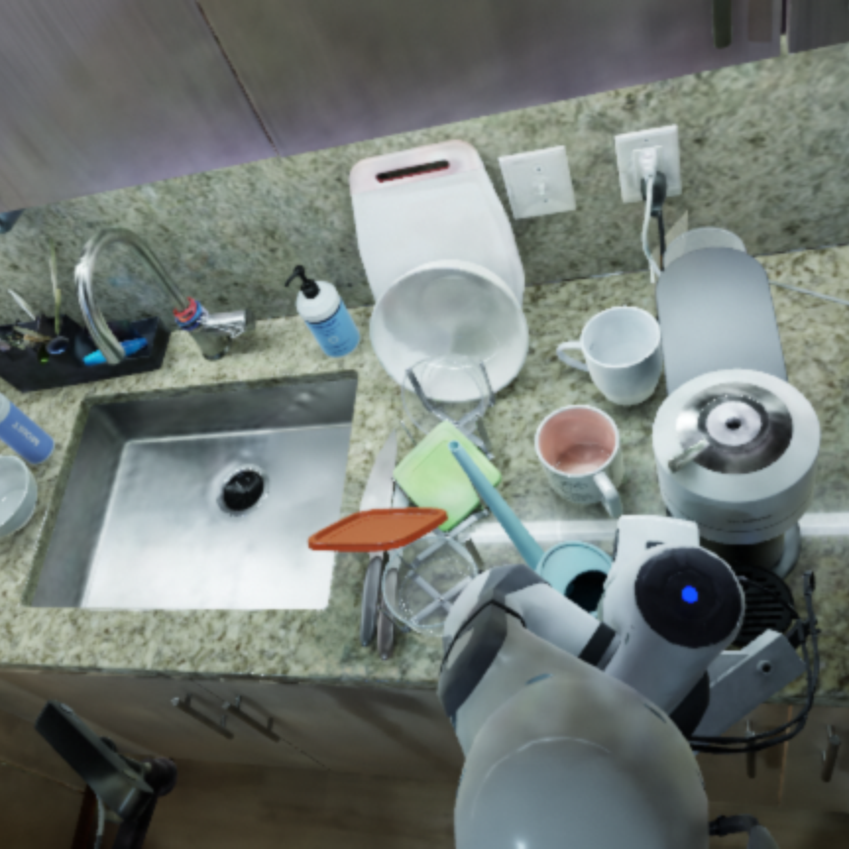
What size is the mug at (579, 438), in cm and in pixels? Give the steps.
Physical size ≈ 12.2 cm
Endpoints: (579, 404), (579, 502)
Size in pixels = 502 - 404 = 98 px
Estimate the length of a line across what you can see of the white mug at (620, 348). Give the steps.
Physical size ≈ 11.3 cm
Endpoints: (588, 322), (658, 380)
Size in pixels = √((658 - 588)² + (380 - 322)²) = 91 px
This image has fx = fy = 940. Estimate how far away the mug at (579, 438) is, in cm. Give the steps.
Distance from the camera = focal length · physical size / size in pixels = 940 · 12.2 / 98 = 117.0 cm
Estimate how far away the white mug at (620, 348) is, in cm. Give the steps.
Distance from the camera = focal length · physical size / size in pixels = 940 · 11.3 / 91 = 116.7 cm
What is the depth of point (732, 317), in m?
0.924
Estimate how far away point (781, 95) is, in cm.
106.7
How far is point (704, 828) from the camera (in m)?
0.388
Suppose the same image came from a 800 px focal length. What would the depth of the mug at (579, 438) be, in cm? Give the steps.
Distance from the camera = focal length · physical size / size in pixels = 800 · 12.2 / 98 = 99.6 cm
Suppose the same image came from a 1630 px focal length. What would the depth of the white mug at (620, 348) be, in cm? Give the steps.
Distance from the camera = focal length · physical size / size in pixels = 1630 · 11.3 / 91 = 202.4 cm
